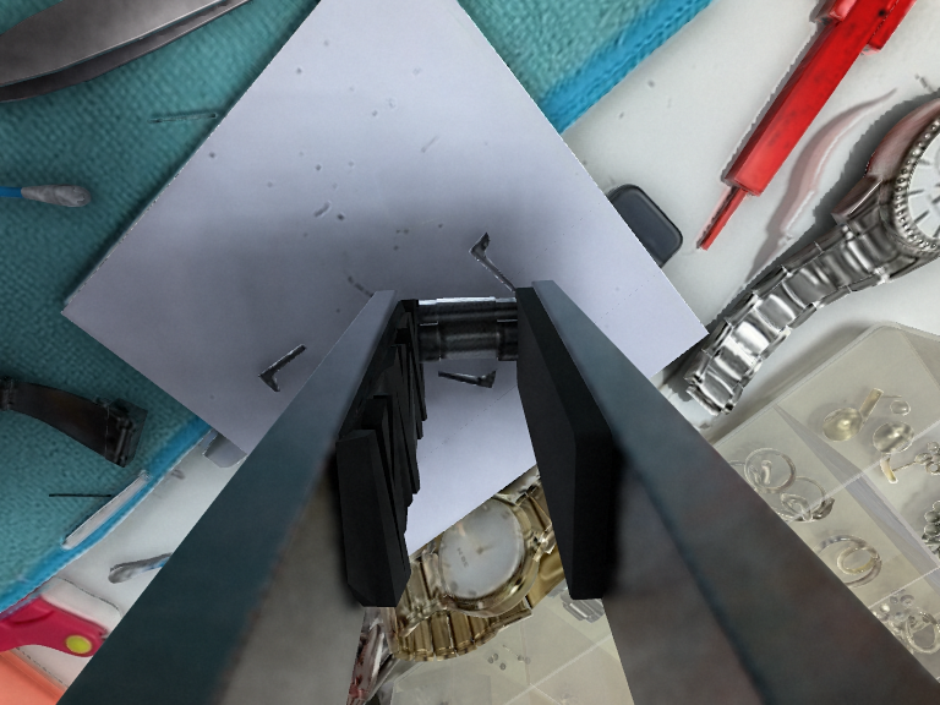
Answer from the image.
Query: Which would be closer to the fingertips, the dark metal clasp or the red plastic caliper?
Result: The red plastic caliper
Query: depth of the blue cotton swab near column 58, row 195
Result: 112 millimeters
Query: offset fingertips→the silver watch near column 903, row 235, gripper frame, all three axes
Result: Right 108 millimeters, up 12 millimeters, forward 38 millimeters
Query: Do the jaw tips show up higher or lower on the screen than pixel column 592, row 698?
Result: Higher
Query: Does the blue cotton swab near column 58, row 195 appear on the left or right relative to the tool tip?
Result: Left
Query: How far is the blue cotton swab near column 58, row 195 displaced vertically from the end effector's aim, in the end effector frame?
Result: Up 22 millimeters
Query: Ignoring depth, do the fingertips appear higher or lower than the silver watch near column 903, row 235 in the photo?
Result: Lower
